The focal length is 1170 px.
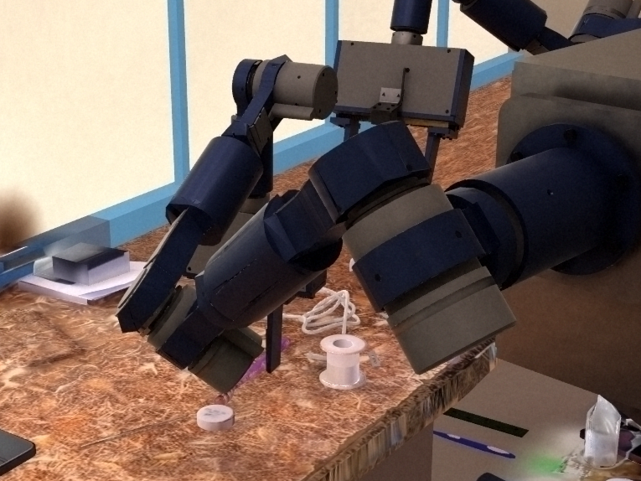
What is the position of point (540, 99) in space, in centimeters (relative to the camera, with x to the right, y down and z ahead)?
(16.8, -10.8, 90.3)

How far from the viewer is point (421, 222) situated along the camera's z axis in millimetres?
740

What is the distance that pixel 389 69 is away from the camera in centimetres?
134.5

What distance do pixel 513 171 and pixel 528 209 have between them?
4.1 centimetres

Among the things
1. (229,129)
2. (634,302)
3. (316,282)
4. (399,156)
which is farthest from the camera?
(316,282)

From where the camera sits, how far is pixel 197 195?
1.06 m

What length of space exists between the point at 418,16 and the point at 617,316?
1.707ft

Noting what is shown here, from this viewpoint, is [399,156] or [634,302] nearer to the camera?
[399,156]

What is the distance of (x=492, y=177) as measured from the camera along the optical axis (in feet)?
2.68

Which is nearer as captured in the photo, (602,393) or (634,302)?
(634,302)

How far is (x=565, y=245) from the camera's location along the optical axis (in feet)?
2.73

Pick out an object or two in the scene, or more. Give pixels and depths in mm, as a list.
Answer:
- grey black box (81, 270): 1548 mm
- translucent bottle (601, 436): 1724 mm
- white cable (345, 295): 1412 mm

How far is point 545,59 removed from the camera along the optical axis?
37.84 inches

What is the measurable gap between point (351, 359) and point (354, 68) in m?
0.34

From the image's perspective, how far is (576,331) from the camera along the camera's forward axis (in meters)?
0.98

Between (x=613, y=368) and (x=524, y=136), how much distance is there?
8.13 inches

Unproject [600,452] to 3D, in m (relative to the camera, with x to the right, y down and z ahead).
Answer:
(0.408, 0.310, 1.733)

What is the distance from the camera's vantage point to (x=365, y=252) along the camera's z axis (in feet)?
2.48
